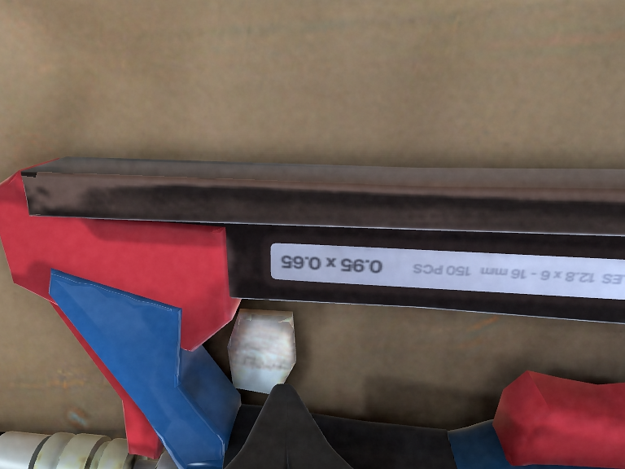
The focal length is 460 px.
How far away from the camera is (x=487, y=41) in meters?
0.102

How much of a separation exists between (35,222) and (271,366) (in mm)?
70

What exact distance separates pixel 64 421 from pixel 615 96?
0.178m

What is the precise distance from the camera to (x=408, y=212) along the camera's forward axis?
3.61 inches

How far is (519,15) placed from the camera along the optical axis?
100 millimetres

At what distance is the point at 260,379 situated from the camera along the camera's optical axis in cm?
13.0

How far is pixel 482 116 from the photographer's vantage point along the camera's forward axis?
0.108 metres

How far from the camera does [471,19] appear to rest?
10.0cm

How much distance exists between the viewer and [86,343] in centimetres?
11.3

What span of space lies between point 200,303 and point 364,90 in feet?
0.200

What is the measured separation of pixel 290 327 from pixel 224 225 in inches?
1.57

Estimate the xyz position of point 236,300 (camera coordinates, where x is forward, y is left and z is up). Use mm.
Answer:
(109, 18, -16)

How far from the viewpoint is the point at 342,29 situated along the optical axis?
0.102 m

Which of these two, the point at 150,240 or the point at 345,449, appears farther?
the point at 345,449

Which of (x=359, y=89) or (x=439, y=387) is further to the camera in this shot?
(x=439, y=387)

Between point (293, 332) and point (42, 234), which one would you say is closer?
point (42, 234)

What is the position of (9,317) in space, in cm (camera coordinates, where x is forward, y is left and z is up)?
(13.1, 9.0, -2.5)
